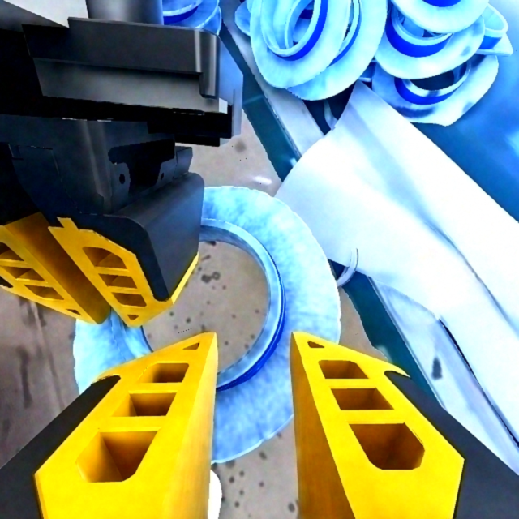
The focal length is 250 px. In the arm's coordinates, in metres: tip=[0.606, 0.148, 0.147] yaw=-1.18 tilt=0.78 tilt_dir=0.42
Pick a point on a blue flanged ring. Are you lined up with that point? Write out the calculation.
Blue flanged ring: pixel (315, 57)
Where the gripper would land if lowered vertically: (258, 334)
Error right in the image ≈ 0.066 m
Error up in the image ≈ 0.296 m
Image right, in the arm's axes = (cos(yaw), sin(yaw)) = (cos(-1.18), sin(-1.18)) = (0.381, -0.925)
Image up, in the arm's axes = (-sin(yaw), cos(yaw)) = (0.925, 0.381)
Move = error right · image right + error up · image up = 0.066 · (0.381, -0.925) + 0.296 · (0.925, 0.381) = (0.299, 0.052) m
New position = tip + move = (0.606, 0.148) + (0.299, 0.052) = (0.905, 0.200) m
Length of the move = √(0.299² + 0.052²) = 0.303 m
Lined up (within 0.02 m)? 0.303 ≥ 0.02, so no
